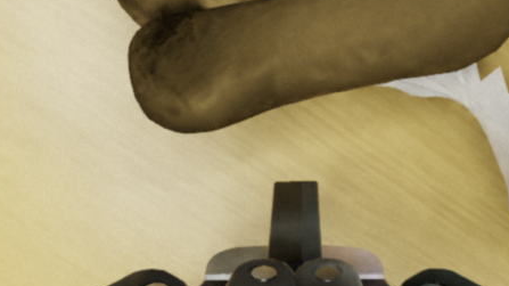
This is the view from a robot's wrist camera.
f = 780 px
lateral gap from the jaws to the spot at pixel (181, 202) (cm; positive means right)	-4
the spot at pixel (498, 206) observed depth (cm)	25
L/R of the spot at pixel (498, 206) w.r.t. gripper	right
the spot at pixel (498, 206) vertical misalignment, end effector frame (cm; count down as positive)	3
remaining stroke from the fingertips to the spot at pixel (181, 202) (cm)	6
